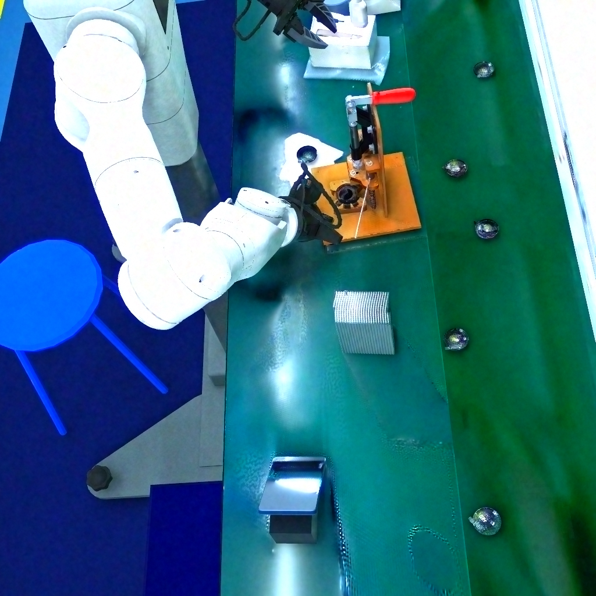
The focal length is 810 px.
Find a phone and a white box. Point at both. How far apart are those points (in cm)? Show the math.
Phone: at (294, 478), depth ~ 127.9 cm
White box: at (365, 48), depth ~ 170.5 cm
Difference across the image ~ 82.1 cm
Depth difference = 170.5 - 127.9 = 42.6 cm
Straight-line distance = sqrt(difference across the image**2 + depth difference**2) = sqrt(82.1**2 + 42.6**2) = 92.5 cm
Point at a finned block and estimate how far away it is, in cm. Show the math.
Pixel: (364, 308)
Edges: (334, 322), (392, 322)
Size in the image = 392 - 334 = 58 px
Real size ~ 9.6 cm
Depth = focal length * real size / size in the image = 810 * 9.6 / 58 = 134.1 cm
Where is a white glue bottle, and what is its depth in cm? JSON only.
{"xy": [360, 7], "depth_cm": 167.6}
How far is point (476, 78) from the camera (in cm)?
170.0
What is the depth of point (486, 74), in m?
1.688
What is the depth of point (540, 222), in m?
1.508
